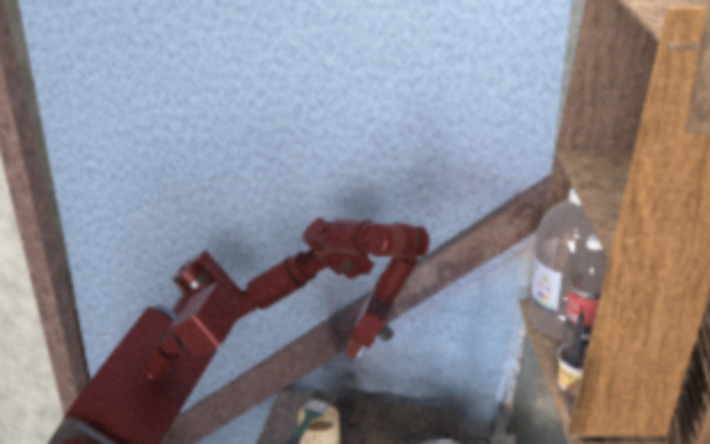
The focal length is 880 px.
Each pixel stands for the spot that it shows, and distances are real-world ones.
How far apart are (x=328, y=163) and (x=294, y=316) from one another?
1.486ft

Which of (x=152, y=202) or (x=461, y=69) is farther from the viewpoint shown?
(x=152, y=202)

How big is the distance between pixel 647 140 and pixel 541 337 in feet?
2.160

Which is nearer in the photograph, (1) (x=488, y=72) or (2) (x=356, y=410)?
(1) (x=488, y=72)

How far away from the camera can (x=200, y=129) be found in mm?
2028

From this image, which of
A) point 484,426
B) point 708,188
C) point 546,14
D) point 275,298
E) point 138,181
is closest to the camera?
point 708,188

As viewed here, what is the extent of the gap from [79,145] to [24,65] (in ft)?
0.769

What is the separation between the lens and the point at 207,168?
207.5 centimetres

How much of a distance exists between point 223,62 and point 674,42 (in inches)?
40.17

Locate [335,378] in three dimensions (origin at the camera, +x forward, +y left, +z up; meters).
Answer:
(2.314, 0.052, -0.414)

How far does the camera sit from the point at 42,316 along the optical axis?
2317mm

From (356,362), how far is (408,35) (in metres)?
0.883

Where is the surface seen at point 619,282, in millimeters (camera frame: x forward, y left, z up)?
(1428, -430, -99)

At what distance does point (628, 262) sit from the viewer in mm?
1411

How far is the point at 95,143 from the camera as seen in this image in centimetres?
209.8

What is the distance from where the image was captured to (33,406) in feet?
8.519

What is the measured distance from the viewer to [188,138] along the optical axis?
2.045 meters

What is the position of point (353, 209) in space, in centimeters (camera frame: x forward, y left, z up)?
(205.7, 0.3, 3.0)

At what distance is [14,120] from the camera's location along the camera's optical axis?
2.041m

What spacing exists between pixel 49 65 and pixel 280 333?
2.846 ft

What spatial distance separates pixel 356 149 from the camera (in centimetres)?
198.1

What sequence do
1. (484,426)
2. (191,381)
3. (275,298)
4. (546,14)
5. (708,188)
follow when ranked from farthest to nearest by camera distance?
1. (484,426)
2. (275,298)
3. (546,14)
4. (191,381)
5. (708,188)

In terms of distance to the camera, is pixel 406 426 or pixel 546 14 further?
pixel 406 426
